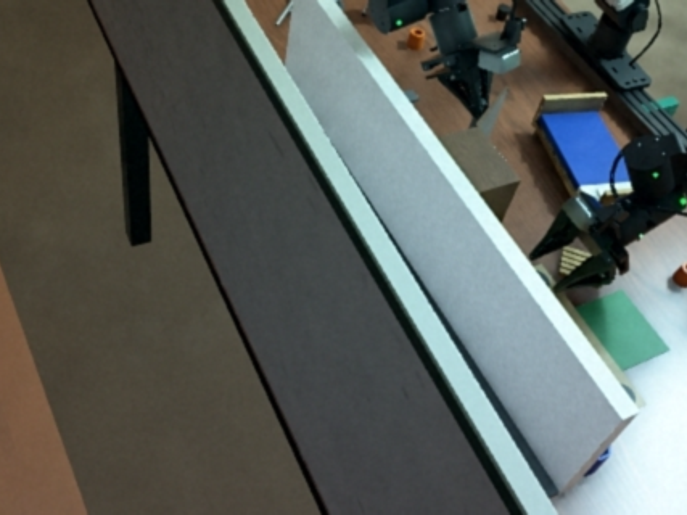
1. Looking at this photo, what's the depth of the spot at pixel (454, 303), in mm? Leave out the unit.
1080
2. distance from camera to the spot at pixel (485, 306), in mm? Leave out the unit.
1016
3. Check whether the spot at pixel (612, 214) lies at a greater depth than the spot at pixel (364, 28).
no
4. Which is farther from the spot the photo was taken from, the spot at pixel (573, 24) or the spot at pixel (255, 353)?
spot at pixel (573, 24)
5. How far into the scene is the spot at pixel (526, 185), counting from the camera, in mm? Leave out the unit.
1305
